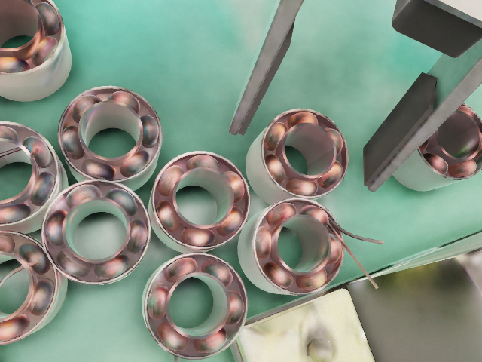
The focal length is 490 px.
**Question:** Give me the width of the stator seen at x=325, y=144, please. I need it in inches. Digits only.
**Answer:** 2.1

